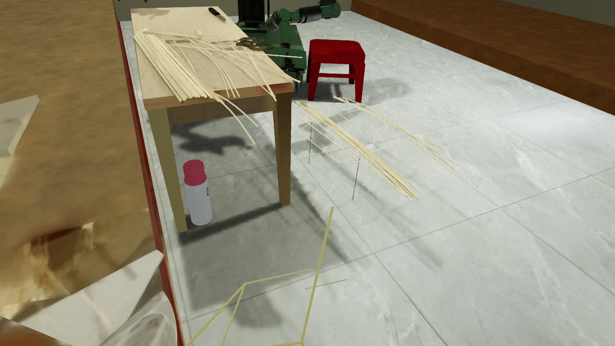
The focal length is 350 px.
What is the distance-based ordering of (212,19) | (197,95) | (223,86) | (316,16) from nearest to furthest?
(197,95), (223,86), (212,19), (316,16)

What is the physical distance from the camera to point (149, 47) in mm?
970

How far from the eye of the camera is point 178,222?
1.01m

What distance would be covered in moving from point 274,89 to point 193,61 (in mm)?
266

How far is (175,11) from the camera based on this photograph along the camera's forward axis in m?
1.42

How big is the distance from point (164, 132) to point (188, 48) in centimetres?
35.1

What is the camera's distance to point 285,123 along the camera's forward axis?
95.6 cm

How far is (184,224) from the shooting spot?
101.7cm

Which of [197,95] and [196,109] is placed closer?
[197,95]

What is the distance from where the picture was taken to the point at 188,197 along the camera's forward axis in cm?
100.5

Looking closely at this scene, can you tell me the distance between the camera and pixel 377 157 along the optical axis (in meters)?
1.07

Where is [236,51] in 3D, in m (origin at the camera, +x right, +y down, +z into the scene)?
(-0.212, -0.362, 1.046)

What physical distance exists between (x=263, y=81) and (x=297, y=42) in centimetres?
102.9

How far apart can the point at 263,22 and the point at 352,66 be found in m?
0.54

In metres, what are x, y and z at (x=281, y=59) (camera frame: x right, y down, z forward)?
(-0.097, -0.418, 1.303)

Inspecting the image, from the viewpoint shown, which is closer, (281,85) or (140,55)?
(281,85)

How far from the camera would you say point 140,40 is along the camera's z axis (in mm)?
1034
